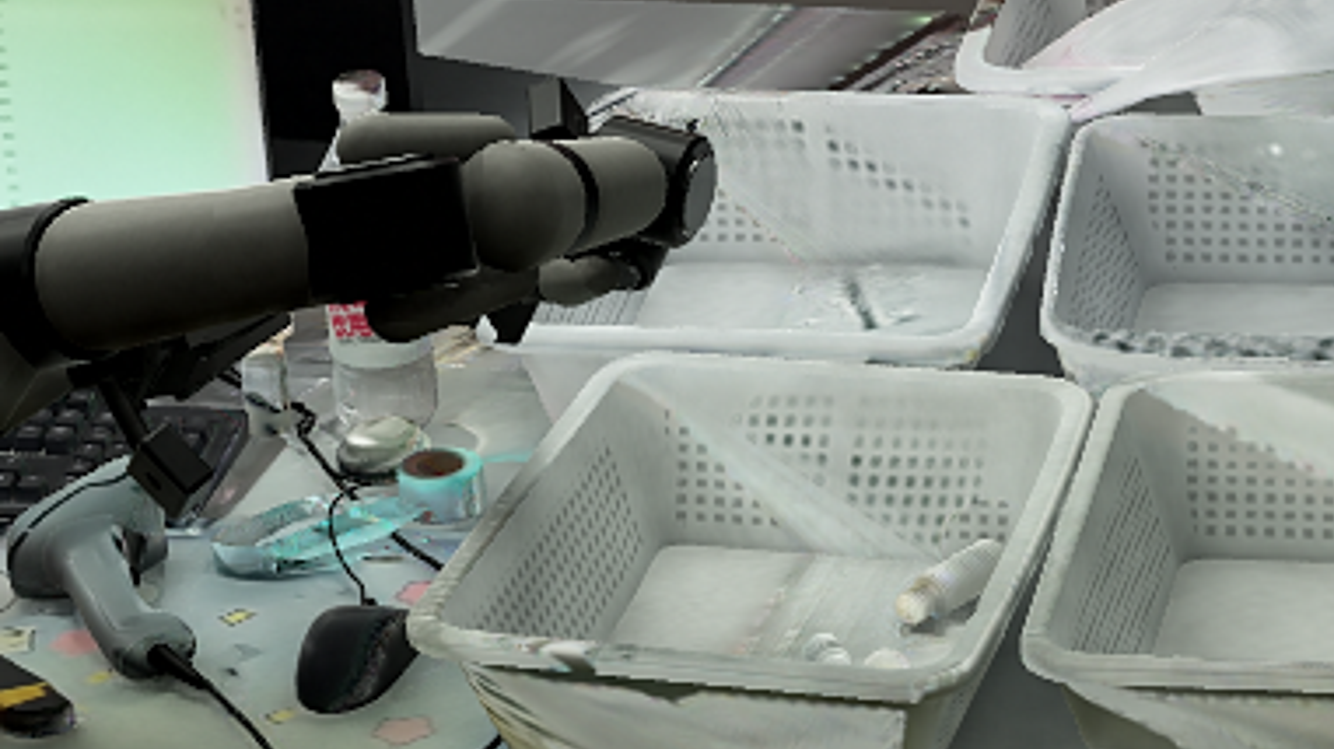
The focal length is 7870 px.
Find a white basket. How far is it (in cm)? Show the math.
Position in the image: (723, 516)
Opposite edges: (459, 547), (1020, 598)
Size in pixels = sqrt((1020 - 459)^2 + (598 - 547)^2) = 563 px
Physical size ≈ 32.9 cm
Depth = focal length * physical size / size in pixels = 7870 * 32.9 / 563 = 459.9 cm
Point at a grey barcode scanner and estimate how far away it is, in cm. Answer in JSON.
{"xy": [68, 526], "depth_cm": 460.8}
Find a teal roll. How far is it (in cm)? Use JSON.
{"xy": [456, 477], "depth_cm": 470.4}
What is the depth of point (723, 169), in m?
5.019
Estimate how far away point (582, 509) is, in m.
4.561
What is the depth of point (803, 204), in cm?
501.6
